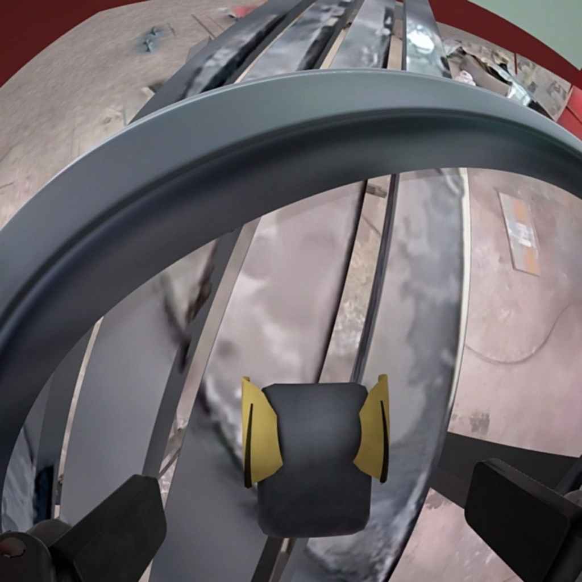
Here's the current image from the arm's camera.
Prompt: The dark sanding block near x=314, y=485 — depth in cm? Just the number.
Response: 9.9

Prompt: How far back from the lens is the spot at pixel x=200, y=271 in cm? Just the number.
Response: 14.4

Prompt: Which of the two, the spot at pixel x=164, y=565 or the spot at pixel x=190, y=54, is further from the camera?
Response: spot at pixel x=190, y=54

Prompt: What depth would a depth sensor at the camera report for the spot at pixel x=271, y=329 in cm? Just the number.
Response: 13.5

